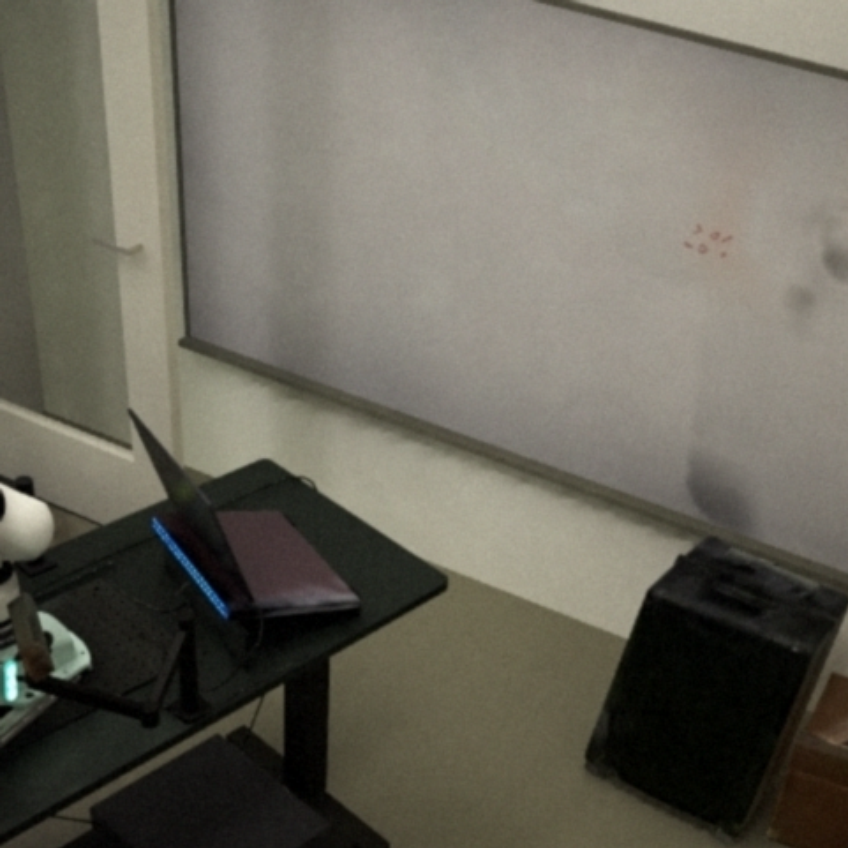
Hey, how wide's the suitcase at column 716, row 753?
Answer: 48 cm.
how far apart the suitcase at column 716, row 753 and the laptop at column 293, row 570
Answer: 124 cm.
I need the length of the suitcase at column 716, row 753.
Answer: 68 cm.
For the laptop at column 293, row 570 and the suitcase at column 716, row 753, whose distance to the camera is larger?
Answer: The suitcase.
